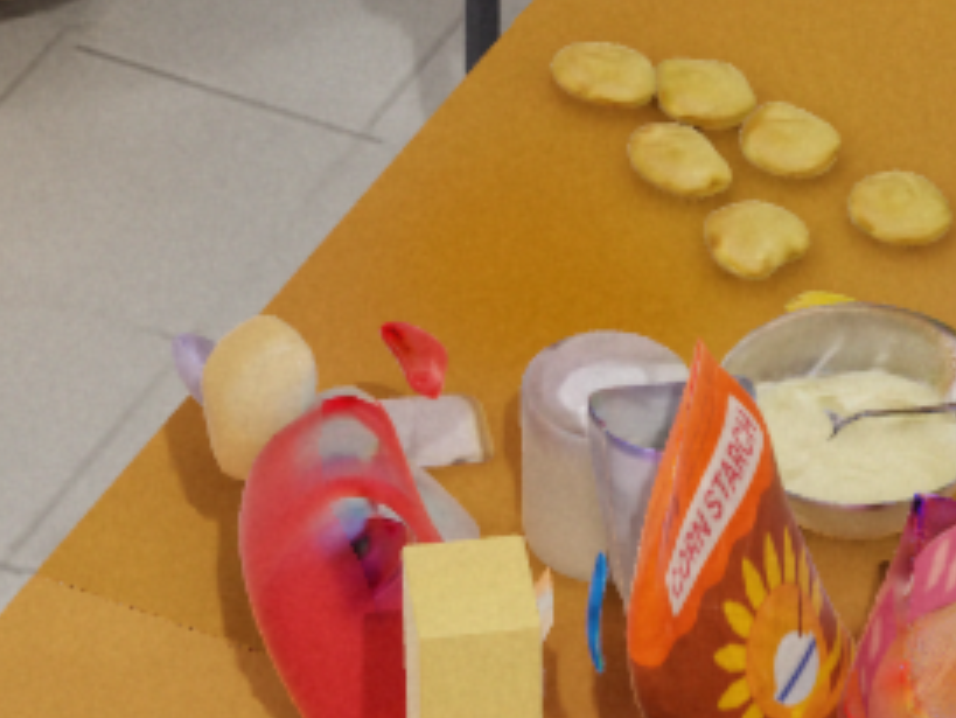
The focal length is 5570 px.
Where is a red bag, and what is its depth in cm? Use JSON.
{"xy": [330, 621], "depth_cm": 302.6}
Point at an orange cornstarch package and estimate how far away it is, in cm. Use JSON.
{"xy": [719, 548], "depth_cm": 302.2}
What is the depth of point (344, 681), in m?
3.04
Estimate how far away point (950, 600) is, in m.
3.05
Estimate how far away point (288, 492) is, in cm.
306.2
